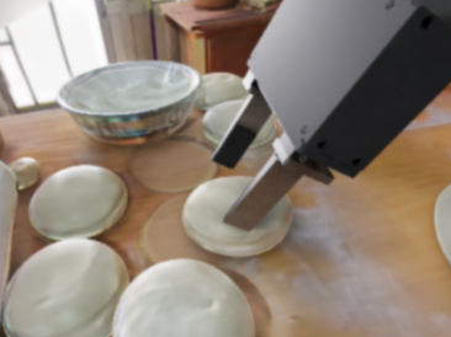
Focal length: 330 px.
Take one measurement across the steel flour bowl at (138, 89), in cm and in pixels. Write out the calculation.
Physical span ≈ 16.7 cm
Opposite edges: (66, 109), (195, 96)
Apparent span = √((195 − 66)² + (109 − 96)²) = 130 px
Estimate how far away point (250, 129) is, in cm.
31.0
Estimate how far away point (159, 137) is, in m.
0.449
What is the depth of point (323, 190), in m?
0.361
